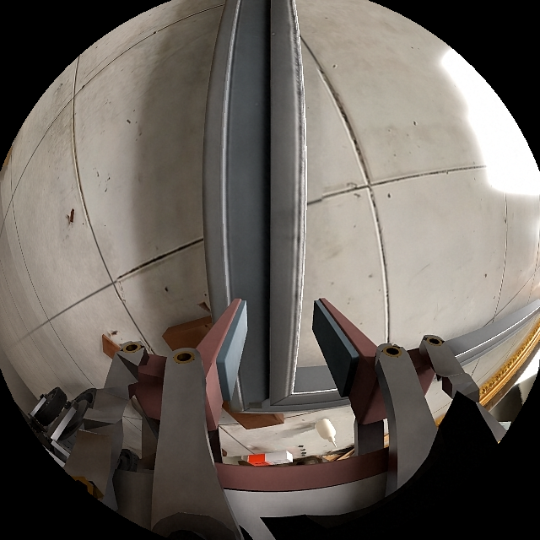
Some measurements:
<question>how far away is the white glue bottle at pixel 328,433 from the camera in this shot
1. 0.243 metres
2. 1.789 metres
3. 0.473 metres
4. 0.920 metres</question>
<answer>1.</answer>
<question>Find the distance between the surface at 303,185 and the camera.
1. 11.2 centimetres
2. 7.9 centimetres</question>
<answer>1.</answer>
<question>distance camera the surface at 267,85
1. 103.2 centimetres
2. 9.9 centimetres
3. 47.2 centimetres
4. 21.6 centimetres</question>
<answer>2.</answer>
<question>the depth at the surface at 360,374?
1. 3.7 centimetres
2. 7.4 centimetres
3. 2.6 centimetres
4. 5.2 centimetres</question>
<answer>4.</answer>
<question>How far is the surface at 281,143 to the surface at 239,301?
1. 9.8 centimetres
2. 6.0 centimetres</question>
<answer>1.</answer>
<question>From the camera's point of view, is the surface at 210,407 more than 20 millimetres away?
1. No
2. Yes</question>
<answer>2.</answer>
